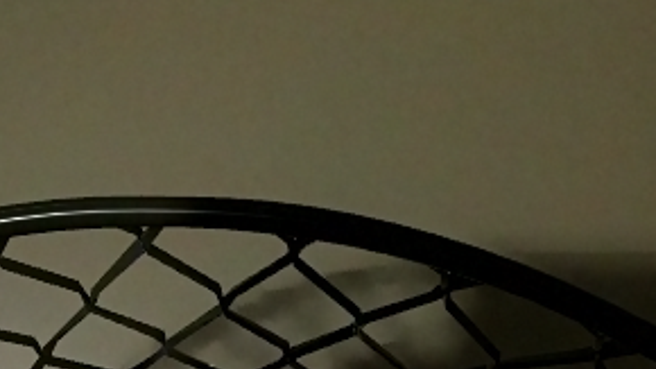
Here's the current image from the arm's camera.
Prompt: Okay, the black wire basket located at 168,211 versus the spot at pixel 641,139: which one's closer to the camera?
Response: the black wire basket located at 168,211

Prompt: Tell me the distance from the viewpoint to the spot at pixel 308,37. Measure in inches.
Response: 8.2 in

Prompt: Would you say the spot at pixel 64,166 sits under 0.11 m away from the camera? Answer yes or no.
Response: no

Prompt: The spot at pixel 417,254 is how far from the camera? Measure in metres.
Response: 0.087 m

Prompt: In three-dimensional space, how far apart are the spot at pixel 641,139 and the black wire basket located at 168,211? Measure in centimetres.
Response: 13.9 cm

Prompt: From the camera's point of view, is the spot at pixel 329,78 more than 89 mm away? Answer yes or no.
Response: yes

